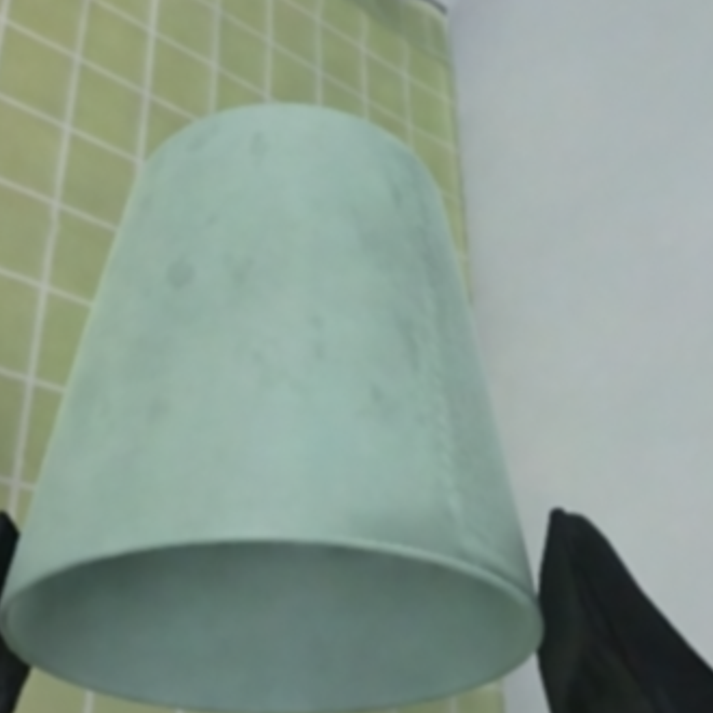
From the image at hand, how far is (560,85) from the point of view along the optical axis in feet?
2.18

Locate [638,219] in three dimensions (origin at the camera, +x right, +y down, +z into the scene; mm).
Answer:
(160, -77, 568)

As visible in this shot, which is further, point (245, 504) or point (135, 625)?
point (135, 625)

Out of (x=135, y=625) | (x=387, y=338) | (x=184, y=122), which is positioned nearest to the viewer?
(x=387, y=338)

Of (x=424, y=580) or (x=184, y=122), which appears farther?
(x=184, y=122)

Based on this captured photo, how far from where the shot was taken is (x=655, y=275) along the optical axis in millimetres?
543

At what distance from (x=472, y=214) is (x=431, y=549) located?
1.958 ft

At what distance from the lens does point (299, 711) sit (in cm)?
16.8

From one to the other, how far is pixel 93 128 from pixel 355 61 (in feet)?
0.80

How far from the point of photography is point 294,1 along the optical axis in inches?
26.20

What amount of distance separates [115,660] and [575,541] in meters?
0.08

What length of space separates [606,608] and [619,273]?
1.529 ft

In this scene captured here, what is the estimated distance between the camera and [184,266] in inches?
5.39

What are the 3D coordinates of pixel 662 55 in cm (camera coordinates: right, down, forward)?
(18.2, -17.9, 60.0)

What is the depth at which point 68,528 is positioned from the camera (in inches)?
4.56

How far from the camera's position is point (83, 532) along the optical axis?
0.11 metres

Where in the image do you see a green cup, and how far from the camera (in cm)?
(305, 463), 11.3 cm

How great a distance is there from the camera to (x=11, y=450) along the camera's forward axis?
0.39 metres
